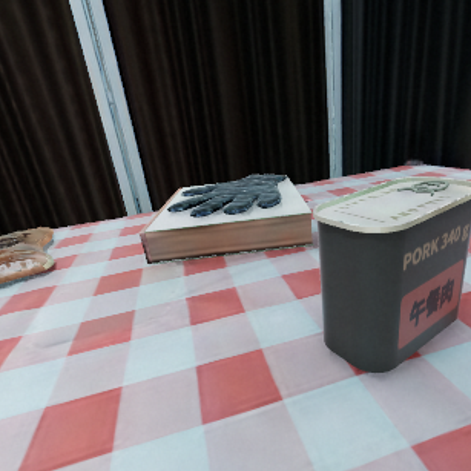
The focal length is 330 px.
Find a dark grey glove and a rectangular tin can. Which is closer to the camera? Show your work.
Dark grey glove: pixel (235, 192), depth ≈ 39.8 cm
Rectangular tin can: pixel (410, 298), depth ≈ 15.9 cm
Compare the depths: 15.9 < 39.8
Closer to the camera: rectangular tin can
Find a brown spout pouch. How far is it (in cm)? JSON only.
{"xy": [32, 260], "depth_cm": 34.0}
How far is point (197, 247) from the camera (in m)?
0.331
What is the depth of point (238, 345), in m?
0.204
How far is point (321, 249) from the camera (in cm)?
16.8
